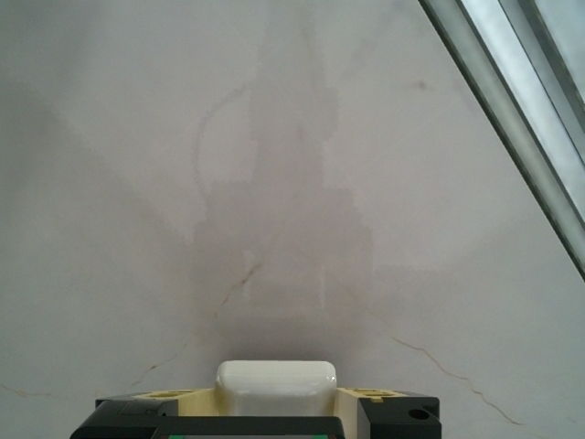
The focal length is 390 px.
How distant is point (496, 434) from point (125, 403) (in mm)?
207

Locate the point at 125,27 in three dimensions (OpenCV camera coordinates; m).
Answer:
(-0.059, -0.068, 0.140)

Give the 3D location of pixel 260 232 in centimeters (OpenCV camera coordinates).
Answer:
(-1.4, 0.6, 17.2)

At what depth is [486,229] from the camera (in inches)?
6.71

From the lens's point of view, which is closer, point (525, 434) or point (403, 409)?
point (403, 409)

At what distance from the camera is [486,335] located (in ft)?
0.634

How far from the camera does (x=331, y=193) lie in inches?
6.48

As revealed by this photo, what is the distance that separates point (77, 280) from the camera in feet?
0.602

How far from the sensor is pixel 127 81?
0.148 m

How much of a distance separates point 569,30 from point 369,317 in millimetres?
139

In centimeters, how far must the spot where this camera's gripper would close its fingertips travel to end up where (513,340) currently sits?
11.9

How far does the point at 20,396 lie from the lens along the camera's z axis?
214 mm

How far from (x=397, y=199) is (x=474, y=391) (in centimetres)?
12.0

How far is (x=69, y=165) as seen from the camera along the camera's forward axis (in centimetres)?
16.1

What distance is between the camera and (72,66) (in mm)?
146

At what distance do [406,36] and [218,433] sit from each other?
5.47 inches

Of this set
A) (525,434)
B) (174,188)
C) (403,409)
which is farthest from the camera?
(525,434)

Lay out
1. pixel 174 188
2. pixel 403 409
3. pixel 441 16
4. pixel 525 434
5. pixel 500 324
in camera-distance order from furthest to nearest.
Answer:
pixel 525 434, pixel 500 324, pixel 174 188, pixel 441 16, pixel 403 409

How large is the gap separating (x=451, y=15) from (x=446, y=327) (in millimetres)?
137

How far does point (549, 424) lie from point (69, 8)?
300mm

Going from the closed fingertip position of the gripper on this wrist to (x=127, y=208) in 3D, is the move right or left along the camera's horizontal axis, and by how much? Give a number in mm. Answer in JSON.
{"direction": "left", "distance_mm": 63}

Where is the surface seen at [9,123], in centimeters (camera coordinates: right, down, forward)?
(-11.1, -3.8, 15.5)

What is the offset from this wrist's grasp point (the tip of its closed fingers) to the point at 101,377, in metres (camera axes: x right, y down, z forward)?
(-0.094, -0.002, 0.022)

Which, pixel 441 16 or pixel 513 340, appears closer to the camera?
pixel 441 16

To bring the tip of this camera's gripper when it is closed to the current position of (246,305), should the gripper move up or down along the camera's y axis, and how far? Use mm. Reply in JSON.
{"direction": "up", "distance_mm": 44}

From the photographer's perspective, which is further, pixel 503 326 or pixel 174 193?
pixel 503 326

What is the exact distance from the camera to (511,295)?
7.24 inches
